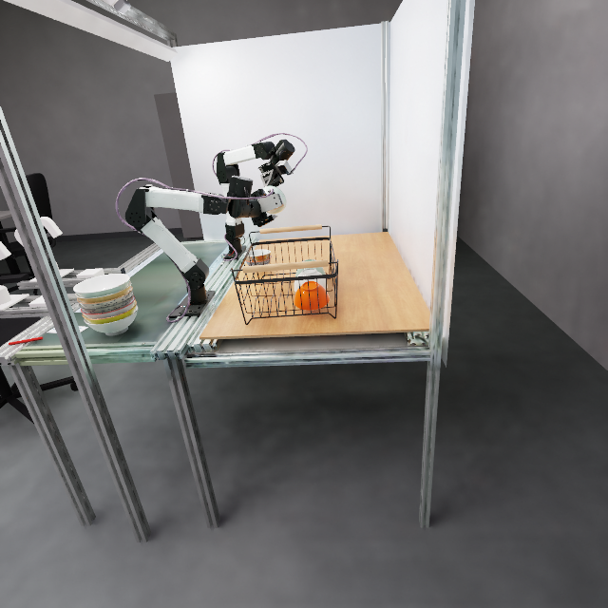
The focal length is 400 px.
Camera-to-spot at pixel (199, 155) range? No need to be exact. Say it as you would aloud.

two hundred eleven centimetres

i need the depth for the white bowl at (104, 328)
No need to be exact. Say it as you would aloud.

one hundred twenty-one centimetres

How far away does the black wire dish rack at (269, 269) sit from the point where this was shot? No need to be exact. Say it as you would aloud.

one hundred twelve centimetres

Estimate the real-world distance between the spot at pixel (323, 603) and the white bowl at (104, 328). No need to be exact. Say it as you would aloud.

one hundred six centimetres

